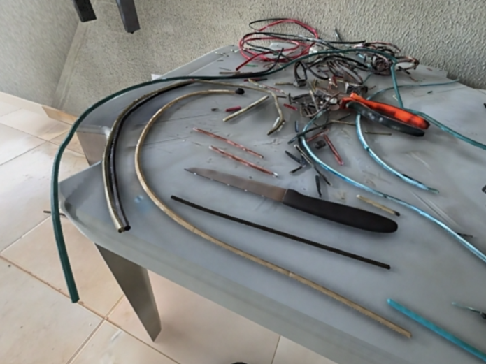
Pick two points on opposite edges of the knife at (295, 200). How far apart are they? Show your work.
Actual size ≈ 23.1 cm
Edge pixels: (183, 168), (397, 229)
Size in the image = √((397 − 183)² + (229 − 168)²) = 223 px
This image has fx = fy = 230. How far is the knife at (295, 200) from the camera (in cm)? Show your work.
Distance from the camera = focal length × actual size ÷ size in the image = 230 × 23.1 ÷ 223 = 23.8 cm
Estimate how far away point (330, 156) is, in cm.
30.8
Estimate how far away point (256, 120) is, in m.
0.36
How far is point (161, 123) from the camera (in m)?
0.35
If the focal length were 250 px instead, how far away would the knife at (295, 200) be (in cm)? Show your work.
Distance from the camera = focal length × actual size ÷ size in the image = 250 × 23.1 ÷ 223 = 25.9 cm
